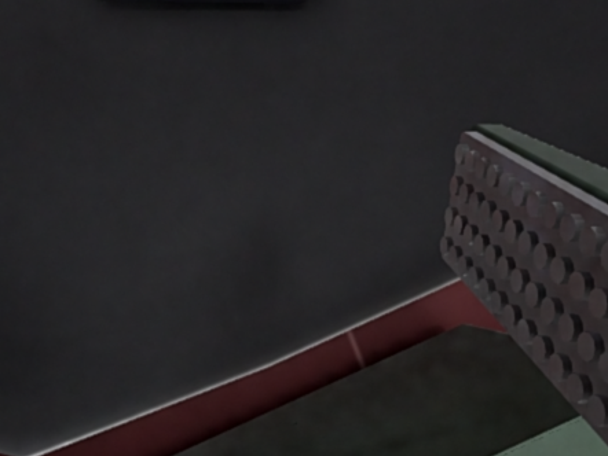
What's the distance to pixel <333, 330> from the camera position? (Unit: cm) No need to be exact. approx. 22 cm
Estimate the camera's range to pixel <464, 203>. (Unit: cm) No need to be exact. approx. 11 cm
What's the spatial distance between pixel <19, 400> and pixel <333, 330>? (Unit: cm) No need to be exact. approx. 10 cm
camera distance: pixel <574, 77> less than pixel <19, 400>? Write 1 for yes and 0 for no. 0
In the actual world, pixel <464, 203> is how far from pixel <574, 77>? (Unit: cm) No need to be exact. approx. 13 cm
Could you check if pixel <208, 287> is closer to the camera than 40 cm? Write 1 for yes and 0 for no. 1
